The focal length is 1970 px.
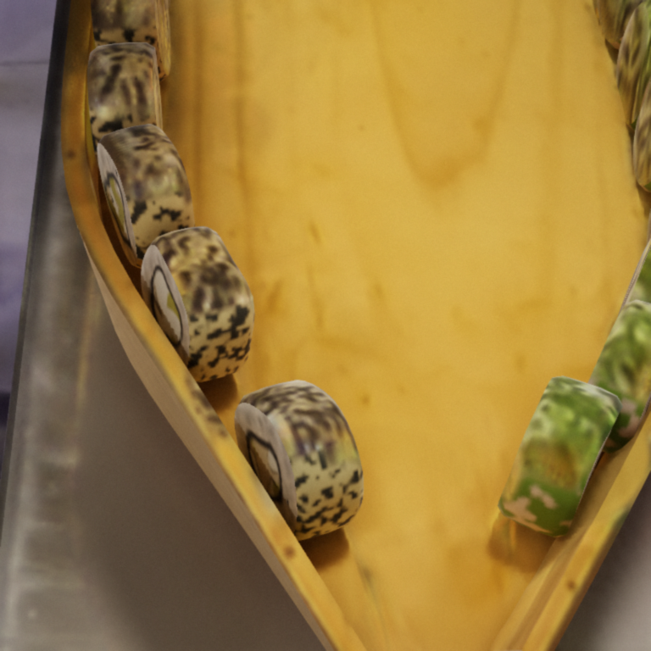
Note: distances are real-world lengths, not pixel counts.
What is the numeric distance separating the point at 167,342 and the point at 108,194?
0.074 m

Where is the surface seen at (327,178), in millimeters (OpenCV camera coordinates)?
(1, -48, 648)

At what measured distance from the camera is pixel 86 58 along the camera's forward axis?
0.651 meters

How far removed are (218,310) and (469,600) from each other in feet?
0.351

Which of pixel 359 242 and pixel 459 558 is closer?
pixel 459 558

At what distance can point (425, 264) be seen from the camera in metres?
0.624

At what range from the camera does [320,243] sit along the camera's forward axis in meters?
0.627

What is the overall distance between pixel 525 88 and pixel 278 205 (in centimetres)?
10.5

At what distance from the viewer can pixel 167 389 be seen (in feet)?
1.848

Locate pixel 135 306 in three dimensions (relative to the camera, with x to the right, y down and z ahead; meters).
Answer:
(-0.055, -0.006, 0.572)

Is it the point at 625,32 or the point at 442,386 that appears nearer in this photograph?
the point at 442,386

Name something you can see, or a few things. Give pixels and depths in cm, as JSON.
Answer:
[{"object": "speckled sushi slice", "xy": [154, 196], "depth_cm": 58.4}, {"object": "green sushi roll slice", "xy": [564, 459], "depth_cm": 52.8}]

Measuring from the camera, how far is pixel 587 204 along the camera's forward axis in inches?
25.40

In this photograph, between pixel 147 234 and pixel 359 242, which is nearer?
pixel 147 234

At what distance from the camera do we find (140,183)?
1.913 feet

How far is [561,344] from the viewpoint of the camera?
603mm

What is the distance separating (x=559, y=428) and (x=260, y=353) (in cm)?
10.6

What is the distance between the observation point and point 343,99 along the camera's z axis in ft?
2.213
